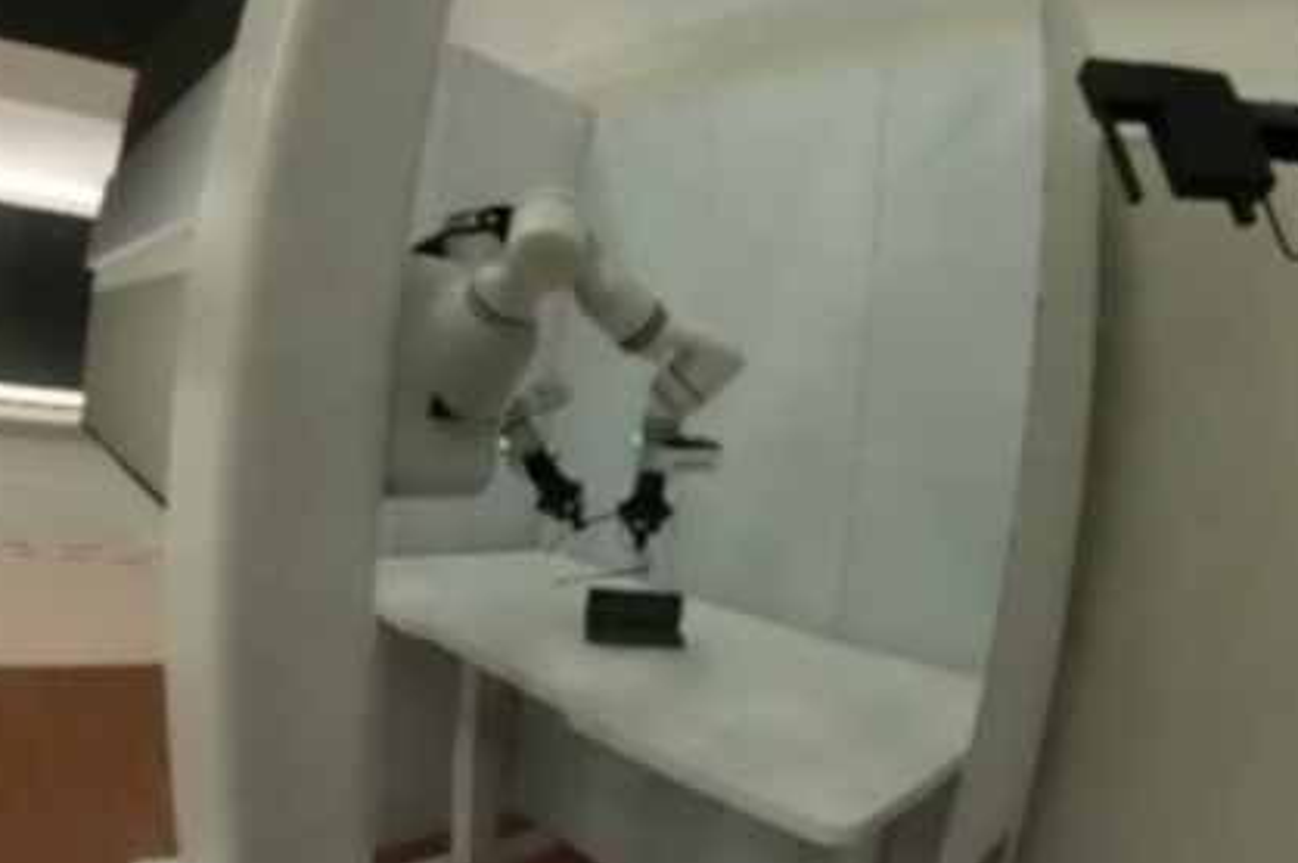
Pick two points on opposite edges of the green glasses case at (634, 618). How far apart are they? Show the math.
Physical size ~ 16.4 cm
Edges: (584, 615), (682, 621)
Size in pixels = sqrt((682 - 584)**2 + (621 - 615)**2) = 98 px
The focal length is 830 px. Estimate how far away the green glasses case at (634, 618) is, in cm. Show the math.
Depth = focal length * physical size / size in pixels = 830 * 16.4 / 98 = 138.9 cm
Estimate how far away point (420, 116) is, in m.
0.876
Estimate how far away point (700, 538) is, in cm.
164.2
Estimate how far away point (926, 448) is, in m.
1.330
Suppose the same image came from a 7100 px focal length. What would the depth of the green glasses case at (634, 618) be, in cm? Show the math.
Depth = focal length * physical size / size in pixels = 7100 * 16.4 / 98 = 1188.2 cm
